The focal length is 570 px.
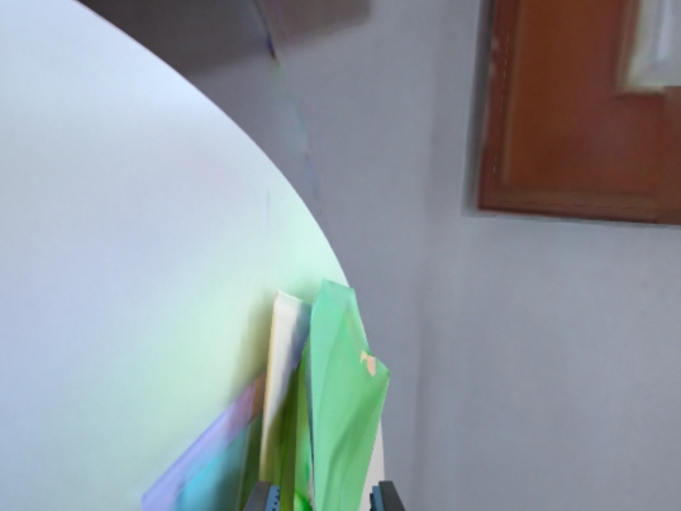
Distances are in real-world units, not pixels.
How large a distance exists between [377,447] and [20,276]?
1.115 feet

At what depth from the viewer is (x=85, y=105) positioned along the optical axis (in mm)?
125

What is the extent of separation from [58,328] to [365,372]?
8.54 inches

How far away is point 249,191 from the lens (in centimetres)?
19.7

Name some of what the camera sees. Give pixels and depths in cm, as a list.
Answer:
- lilac sheet [174, 483]: 17.0 cm

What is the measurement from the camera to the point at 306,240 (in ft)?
0.82

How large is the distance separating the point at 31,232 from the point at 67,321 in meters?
0.02

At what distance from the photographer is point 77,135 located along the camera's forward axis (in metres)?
0.12

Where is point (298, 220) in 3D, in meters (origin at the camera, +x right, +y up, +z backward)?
(-0.018, 0.015, -0.237)

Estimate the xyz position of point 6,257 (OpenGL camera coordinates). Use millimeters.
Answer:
(-66, 0, -111)

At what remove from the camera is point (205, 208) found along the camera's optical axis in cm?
17.3

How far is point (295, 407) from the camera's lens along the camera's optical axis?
0.24m

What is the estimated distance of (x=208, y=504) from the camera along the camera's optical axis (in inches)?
7.42

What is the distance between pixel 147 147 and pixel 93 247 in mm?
30

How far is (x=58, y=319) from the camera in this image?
0.410 ft

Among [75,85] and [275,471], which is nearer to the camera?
[75,85]

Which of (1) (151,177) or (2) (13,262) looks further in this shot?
(1) (151,177)
